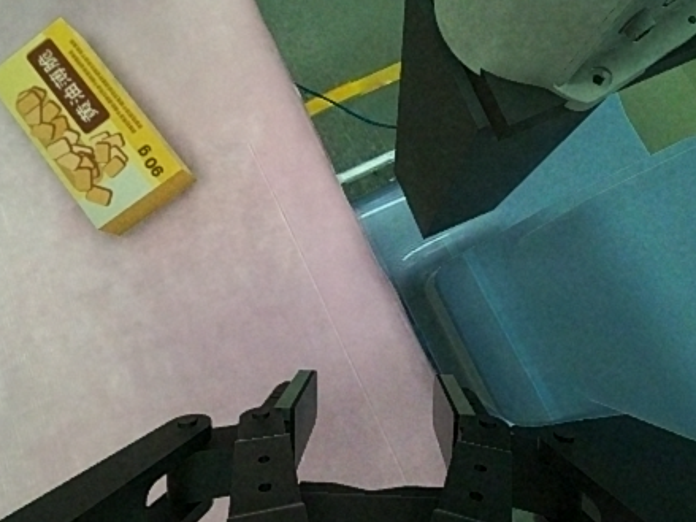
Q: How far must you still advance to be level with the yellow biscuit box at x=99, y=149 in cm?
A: 12.8 centimetres
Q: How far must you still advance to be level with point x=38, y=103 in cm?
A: 13.6 centimetres
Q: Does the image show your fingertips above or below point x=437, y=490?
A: above
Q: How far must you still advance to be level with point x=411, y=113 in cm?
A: 31.1 centimetres
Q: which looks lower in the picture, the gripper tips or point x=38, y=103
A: the gripper tips
